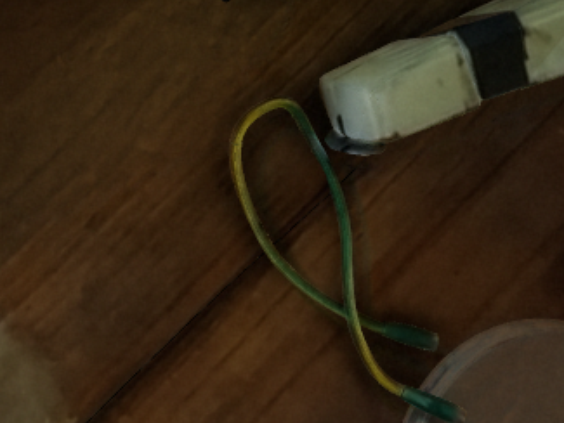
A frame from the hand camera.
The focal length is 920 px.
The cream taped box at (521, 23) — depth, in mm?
304 mm.
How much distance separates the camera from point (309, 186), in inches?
13.5 in.
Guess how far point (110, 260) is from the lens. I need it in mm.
326 mm.
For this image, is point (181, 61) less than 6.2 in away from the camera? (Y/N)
N.
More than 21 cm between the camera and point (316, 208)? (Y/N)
Y.
